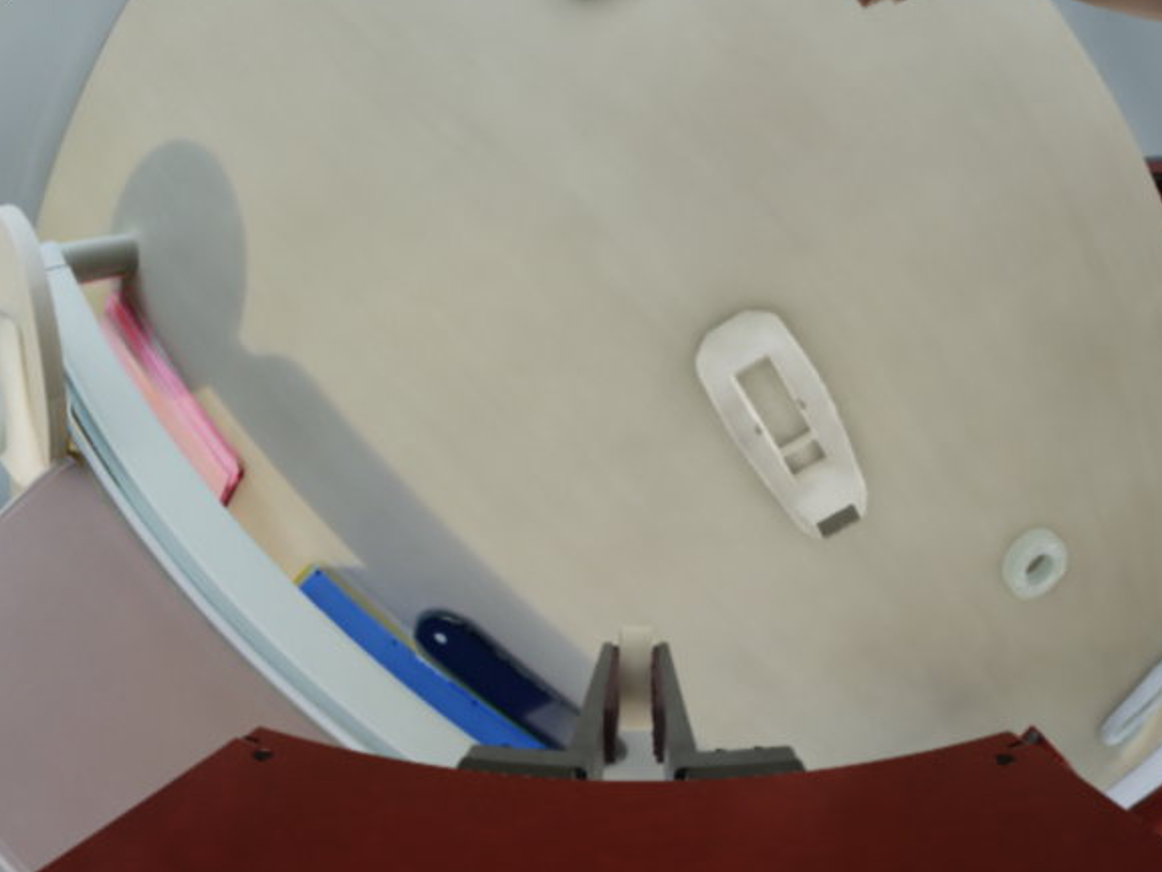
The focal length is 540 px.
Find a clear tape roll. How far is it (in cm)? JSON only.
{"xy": [1035, 580], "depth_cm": 30.2}
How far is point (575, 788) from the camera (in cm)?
8.1
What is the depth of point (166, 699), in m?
0.170
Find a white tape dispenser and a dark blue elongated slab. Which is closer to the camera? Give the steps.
White tape dispenser: pixel (767, 420), depth ≈ 27.9 cm
Dark blue elongated slab: pixel (452, 638), depth ≈ 37.0 cm
Compare the depths: 27.9 < 37.0
Closer: white tape dispenser
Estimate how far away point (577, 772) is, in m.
0.092
